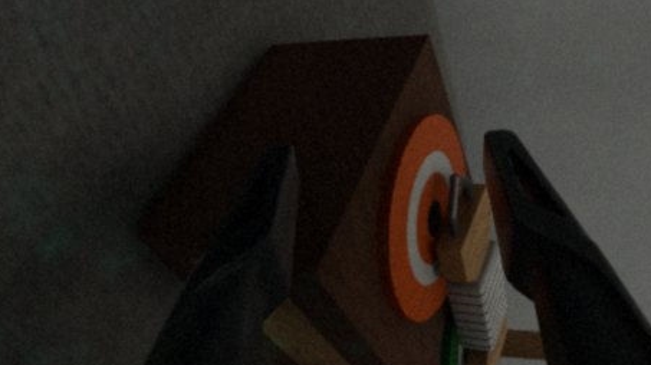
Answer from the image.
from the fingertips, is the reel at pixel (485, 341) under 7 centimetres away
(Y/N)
N

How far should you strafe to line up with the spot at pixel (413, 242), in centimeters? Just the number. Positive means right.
+0.5

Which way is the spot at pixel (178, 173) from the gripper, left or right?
left

